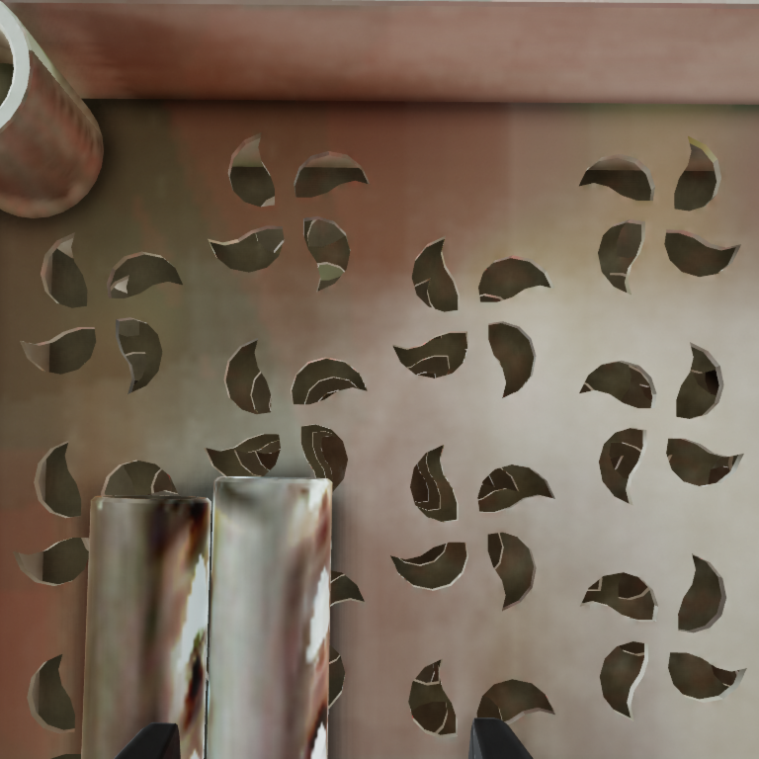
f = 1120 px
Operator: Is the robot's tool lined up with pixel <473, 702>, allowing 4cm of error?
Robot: Yes
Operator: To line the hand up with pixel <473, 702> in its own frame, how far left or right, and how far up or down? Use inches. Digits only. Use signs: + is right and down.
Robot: (+0.7, +0.7)
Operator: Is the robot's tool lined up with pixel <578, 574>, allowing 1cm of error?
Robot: No
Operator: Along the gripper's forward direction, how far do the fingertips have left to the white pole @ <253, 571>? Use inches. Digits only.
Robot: 1.1
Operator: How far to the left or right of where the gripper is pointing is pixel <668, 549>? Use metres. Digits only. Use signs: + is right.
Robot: +0.044
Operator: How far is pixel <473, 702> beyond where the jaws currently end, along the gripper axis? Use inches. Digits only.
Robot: 1.2
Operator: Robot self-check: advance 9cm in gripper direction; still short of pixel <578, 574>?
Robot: No
